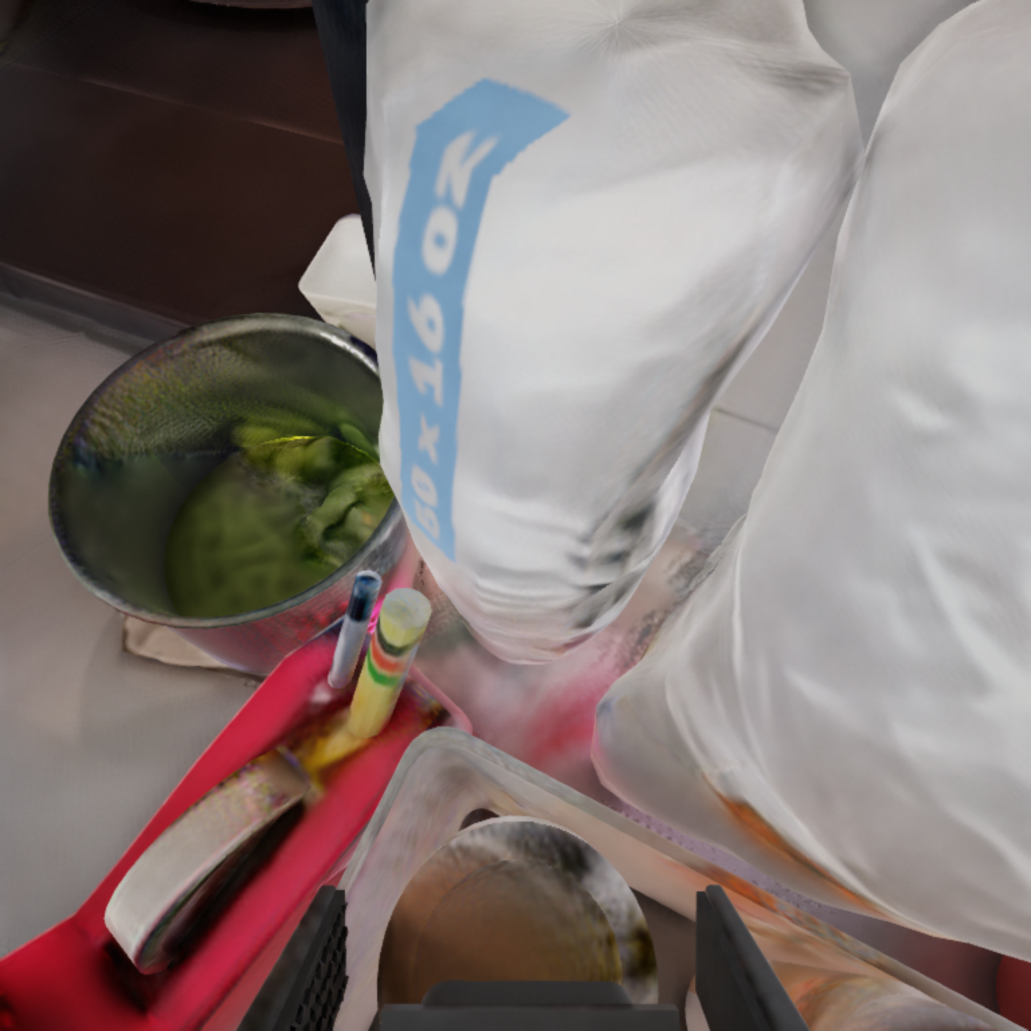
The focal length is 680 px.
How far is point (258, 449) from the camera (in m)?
0.392
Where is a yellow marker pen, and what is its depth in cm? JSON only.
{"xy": [361, 721], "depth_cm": 24.2}
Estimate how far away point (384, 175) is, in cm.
15.6
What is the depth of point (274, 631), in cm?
28.7
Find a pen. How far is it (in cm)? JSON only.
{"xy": [356, 624], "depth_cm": 23.7}
